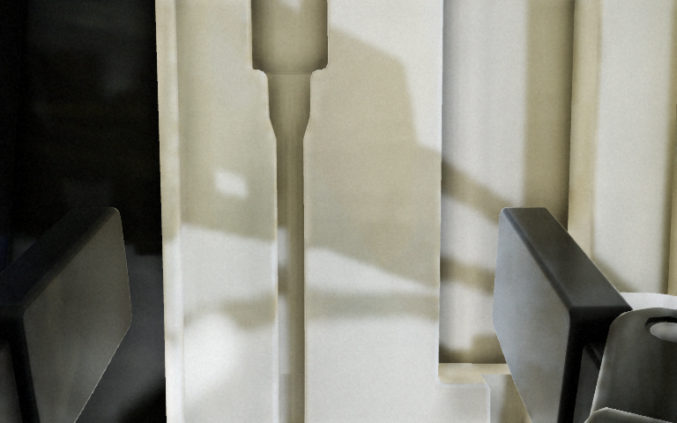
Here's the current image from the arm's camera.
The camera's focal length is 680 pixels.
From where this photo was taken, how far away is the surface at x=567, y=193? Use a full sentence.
The camera is separated from the surface at x=567, y=193 by 13.3 centimetres.
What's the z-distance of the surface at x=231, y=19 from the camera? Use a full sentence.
The distance between the lens and the surface at x=231, y=19 is 11.8 centimetres.
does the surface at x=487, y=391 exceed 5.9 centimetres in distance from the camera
yes
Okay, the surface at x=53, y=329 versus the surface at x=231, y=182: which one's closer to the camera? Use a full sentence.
In the comparison between the surface at x=53, y=329 and the surface at x=231, y=182, the closer to the camera is the surface at x=53, y=329.
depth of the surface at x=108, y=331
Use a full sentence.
From where the picture was taken, the surface at x=108, y=331 is about 10.4 centimetres away.
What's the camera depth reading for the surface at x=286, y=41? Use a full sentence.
From the viewpoint of this photo, the surface at x=286, y=41 is 12.5 centimetres away.
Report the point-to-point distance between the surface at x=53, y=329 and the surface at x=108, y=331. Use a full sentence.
A string stretched from the surface at x=53, y=329 to the surface at x=108, y=331 would measure 2.1 centimetres.
